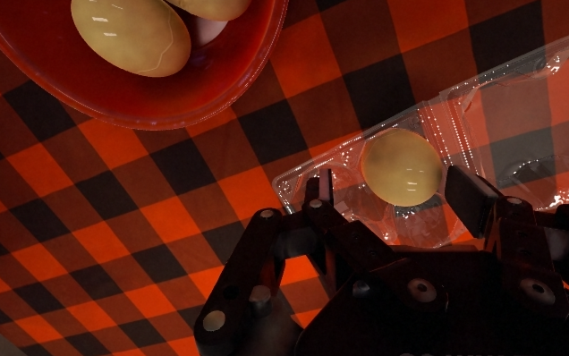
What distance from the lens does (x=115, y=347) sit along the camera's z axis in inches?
14.28

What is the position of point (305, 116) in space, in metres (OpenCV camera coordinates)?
(0.016, -0.045, 0.206)

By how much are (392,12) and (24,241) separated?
1.255 feet

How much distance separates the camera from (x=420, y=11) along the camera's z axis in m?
0.167

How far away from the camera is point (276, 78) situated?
197 millimetres

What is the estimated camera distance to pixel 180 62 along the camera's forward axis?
17.5cm

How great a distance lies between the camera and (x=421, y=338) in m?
0.064

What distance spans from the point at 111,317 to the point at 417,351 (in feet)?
1.225

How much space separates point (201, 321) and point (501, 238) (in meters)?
0.089

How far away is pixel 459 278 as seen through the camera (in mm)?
78

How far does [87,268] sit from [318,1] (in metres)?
0.327

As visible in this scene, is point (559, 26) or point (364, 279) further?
point (559, 26)

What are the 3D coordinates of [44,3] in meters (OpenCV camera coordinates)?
(-0.137, -0.100, 0.175)

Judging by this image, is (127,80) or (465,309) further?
(127,80)

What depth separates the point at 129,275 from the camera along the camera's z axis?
30.5 centimetres

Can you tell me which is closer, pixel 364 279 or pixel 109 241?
pixel 364 279

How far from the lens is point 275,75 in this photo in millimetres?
197
